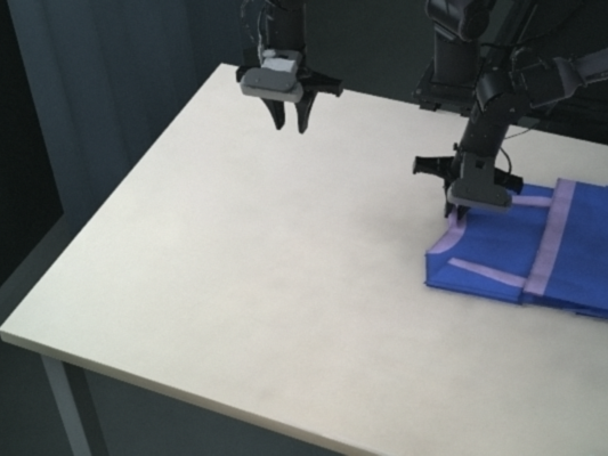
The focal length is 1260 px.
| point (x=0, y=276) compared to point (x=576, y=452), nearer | point (x=576, y=452) |
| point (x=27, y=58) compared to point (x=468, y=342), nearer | point (x=468, y=342) |
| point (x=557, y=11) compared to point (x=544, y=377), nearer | point (x=544, y=377) |
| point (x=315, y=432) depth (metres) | 1.65 |
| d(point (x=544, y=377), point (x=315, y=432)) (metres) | 0.32 |
